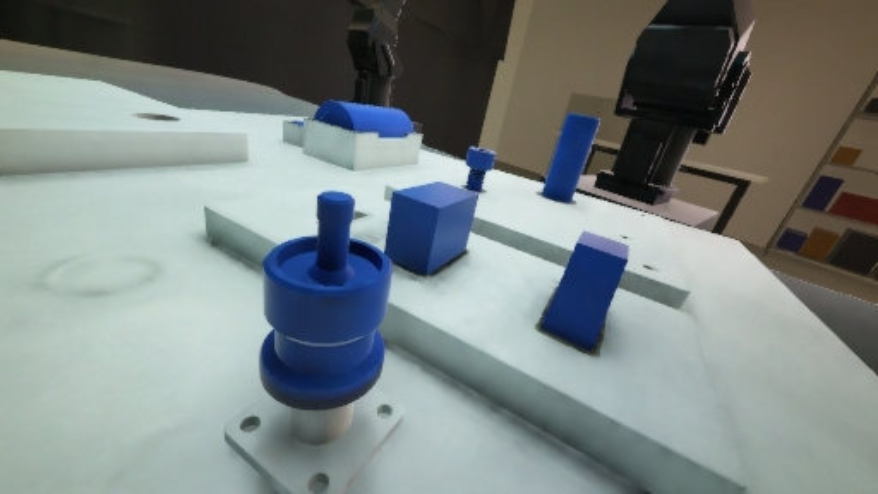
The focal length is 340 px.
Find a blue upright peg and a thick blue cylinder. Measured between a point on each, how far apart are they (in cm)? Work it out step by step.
Blue upright peg: at (575, 153), depth ~ 16.3 cm
Thick blue cylinder: at (371, 115), depth ~ 19.2 cm
Gap across the image ~ 10.9 cm
Depth gap = 19.2 - 16.3 = 2.9 cm
Straight-line distance = sqrt(gap across the image**2 + depth gap**2) = sqrt(10.9**2 + 2.9**2) = 11.3 cm
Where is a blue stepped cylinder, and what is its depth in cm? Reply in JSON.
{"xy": [338, 318], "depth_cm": 3.2}
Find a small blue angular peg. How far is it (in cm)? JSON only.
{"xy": [587, 263], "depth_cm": 6.1}
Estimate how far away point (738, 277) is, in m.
0.144
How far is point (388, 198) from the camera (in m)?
0.138
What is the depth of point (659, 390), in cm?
5.5
